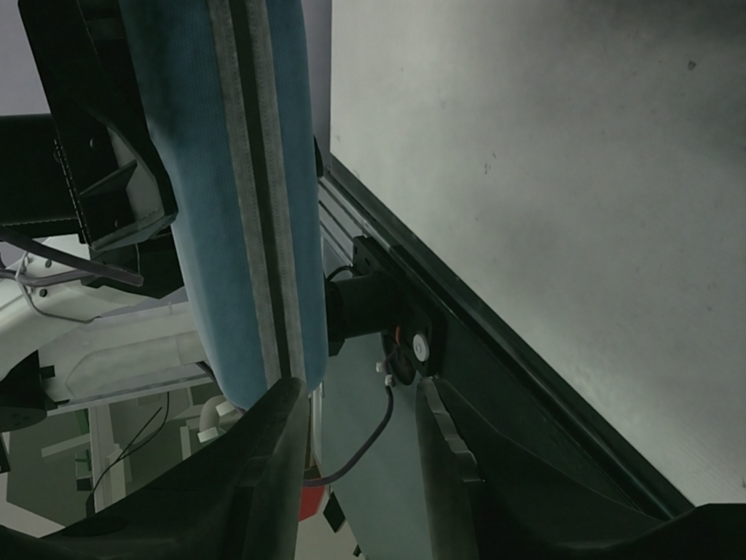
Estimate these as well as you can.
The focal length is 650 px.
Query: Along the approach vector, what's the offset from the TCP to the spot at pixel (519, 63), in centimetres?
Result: 33.2 centimetres
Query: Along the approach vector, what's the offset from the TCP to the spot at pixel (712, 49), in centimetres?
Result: 20.7 centimetres
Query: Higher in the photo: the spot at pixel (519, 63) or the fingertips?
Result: The spot at pixel (519, 63)
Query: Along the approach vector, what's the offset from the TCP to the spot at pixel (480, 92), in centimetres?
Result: 36.3 centimetres
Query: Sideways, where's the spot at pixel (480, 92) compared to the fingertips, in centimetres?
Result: Right: 9.1 centimetres
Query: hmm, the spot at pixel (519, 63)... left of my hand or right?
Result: Right
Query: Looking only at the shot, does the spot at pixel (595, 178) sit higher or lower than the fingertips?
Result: Higher
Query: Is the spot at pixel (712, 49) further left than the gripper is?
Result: No
